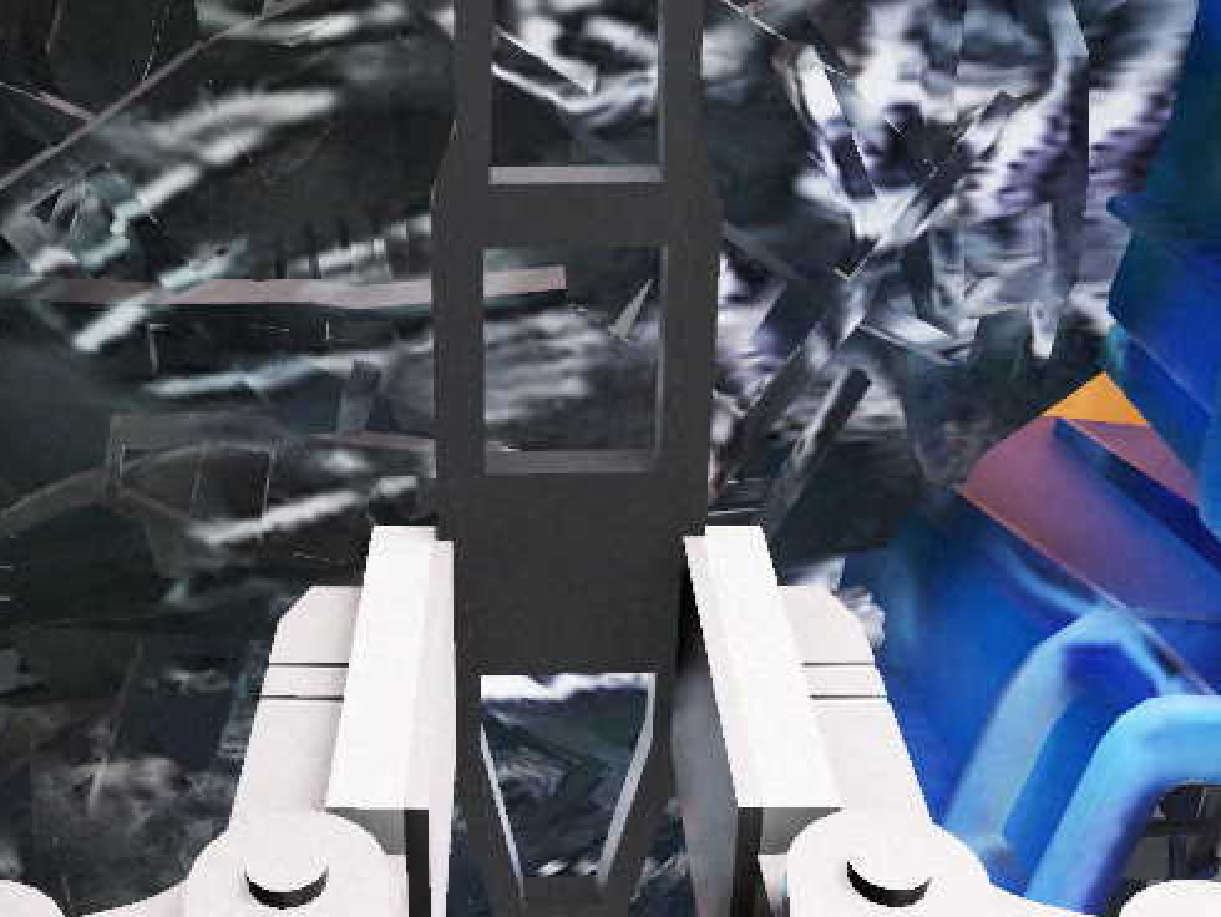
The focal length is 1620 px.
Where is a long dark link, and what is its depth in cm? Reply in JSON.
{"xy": [524, 584], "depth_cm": 13.4}
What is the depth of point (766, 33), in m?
0.204
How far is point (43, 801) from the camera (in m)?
0.248
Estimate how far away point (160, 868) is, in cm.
26.1
